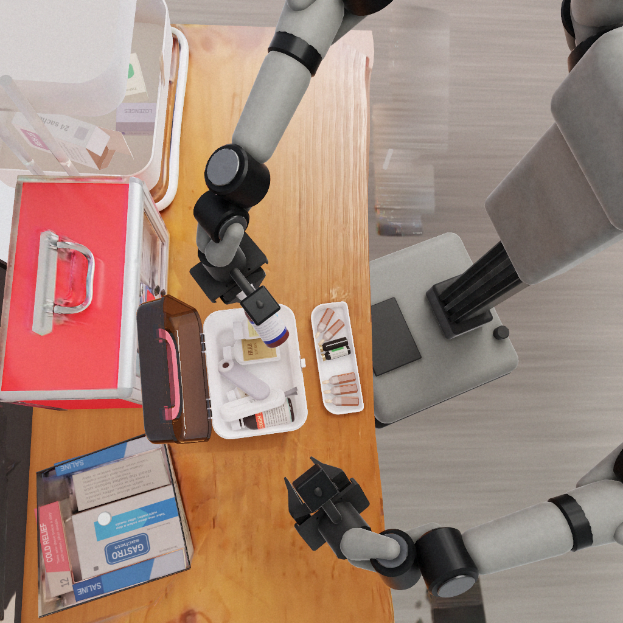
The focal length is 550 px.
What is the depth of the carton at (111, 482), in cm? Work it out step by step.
Actual size ≈ 14.5 cm
Opposite edges: (75, 493), (165, 466)
Size in the image = √((165 − 75)² + (493 − 466)²) = 94 px
Depth = focal length × actual size / size in the image = 550 × 14.5 / 94 = 84.8 cm
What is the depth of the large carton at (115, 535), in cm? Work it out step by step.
Actual size ≈ 15.8 cm
Opposite edges: (77, 547), (178, 516)
Size in the image = √((178 − 77)² + (547 − 516)²) = 106 px
Depth = focal length × actual size / size in the image = 550 × 15.8 / 106 = 82.0 cm
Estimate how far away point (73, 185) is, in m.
0.837
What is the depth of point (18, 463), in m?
0.938
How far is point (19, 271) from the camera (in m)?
0.800
